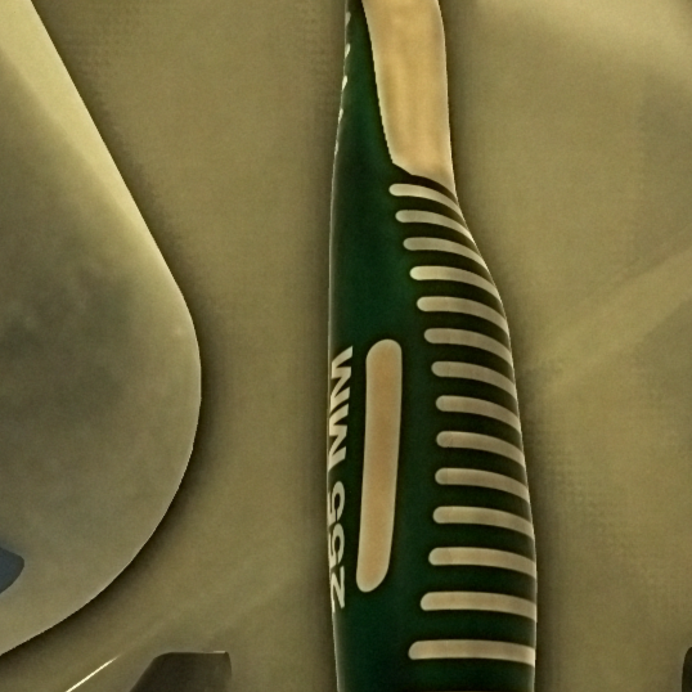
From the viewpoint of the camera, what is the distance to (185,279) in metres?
0.154

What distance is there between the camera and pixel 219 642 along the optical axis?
0.427 feet

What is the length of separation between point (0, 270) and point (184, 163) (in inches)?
3.10

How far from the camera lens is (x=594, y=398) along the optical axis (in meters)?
0.135

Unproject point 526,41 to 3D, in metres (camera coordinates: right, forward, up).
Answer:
(0.029, 0.161, 0.048)

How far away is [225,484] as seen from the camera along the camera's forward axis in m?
0.140

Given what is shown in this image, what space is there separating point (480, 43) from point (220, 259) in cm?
5.4

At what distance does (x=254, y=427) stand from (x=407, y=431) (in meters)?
0.035

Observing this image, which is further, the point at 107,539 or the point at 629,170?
the point at 629,170

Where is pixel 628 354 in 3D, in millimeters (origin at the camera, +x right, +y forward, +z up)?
(39, 137, -1)

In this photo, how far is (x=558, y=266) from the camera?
145 mm

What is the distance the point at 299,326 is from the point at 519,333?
0.032 m

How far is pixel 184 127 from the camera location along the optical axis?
165mm

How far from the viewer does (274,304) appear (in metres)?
0.150

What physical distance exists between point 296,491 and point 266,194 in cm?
4.8

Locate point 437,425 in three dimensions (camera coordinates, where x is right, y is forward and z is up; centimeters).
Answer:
(1.0, 11.4, -0.9)

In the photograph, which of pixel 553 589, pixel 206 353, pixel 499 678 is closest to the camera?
pixel 499 678

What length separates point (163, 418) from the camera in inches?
4.97

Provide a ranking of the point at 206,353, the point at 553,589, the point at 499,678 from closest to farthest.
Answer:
1. the point at 499,678
2. the point at 553,589
3. the point at 206,353

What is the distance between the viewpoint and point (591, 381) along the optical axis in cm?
13.6

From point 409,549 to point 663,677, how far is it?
39 mm

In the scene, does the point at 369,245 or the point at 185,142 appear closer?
the point at 369,245
